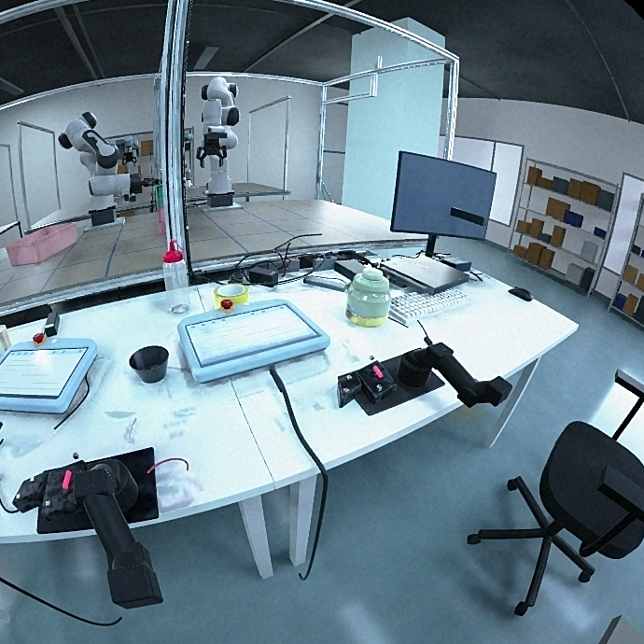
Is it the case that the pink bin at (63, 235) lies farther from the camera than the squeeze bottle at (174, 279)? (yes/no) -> yes
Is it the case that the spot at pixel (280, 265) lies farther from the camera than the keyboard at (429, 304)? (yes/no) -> yes
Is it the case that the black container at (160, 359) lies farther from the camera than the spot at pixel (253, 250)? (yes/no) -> no
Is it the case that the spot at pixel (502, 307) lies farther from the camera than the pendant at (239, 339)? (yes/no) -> yes
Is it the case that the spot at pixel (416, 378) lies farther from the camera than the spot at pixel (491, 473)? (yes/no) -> no
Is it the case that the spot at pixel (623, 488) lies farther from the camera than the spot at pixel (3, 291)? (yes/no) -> no
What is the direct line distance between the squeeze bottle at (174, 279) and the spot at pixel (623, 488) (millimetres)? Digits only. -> 1199
